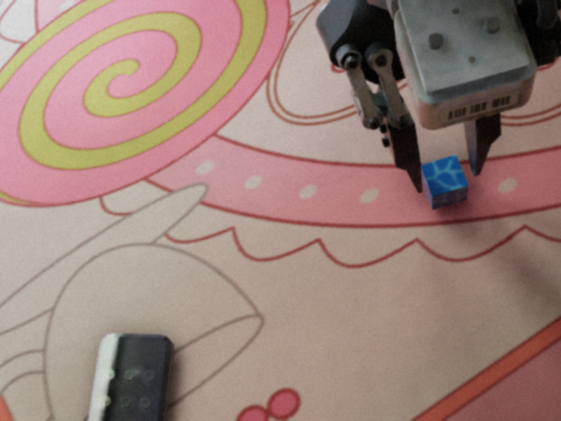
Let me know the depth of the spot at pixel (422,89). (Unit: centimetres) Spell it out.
Twenty-nine centimetres.
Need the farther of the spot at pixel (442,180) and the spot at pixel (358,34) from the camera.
The spot at pixel (442,180).
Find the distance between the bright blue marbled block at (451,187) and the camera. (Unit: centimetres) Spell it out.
Forty-three centimetres.
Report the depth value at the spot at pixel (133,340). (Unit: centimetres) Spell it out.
Forty-four centimetres.
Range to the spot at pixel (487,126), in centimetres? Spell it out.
Forty centimetres.
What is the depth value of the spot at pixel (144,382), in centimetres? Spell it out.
Forty-three centimetres.
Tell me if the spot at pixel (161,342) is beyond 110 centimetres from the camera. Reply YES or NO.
NO.
